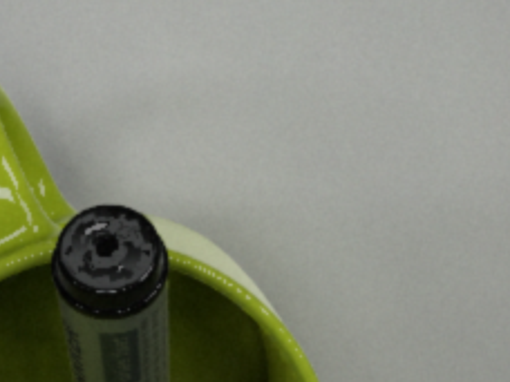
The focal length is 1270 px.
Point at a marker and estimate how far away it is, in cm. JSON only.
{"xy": [121, 253], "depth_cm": 20.0}
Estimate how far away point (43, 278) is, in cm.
31.0
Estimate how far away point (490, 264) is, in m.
0.32
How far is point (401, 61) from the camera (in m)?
0.31
